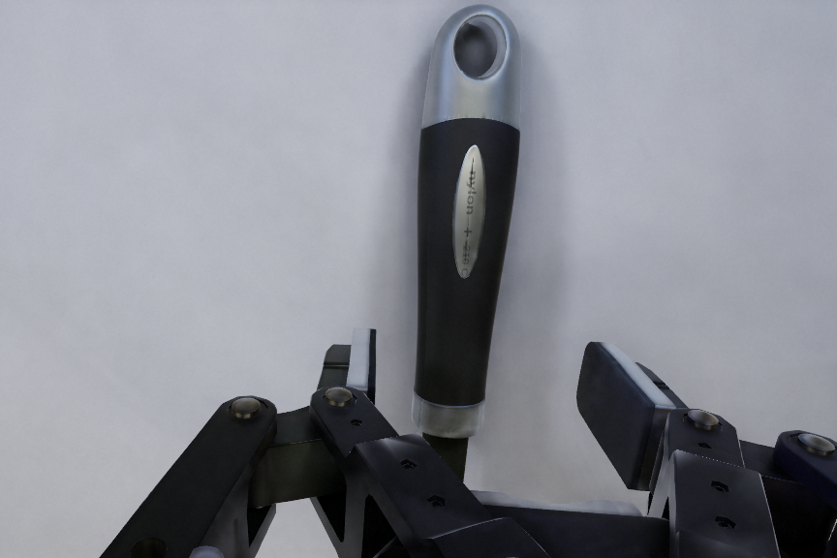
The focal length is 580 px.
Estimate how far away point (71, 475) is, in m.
0.236
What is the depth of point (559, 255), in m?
0.197
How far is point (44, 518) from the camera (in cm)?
24.4
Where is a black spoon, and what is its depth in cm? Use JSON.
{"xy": [482, 153], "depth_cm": 16.5}
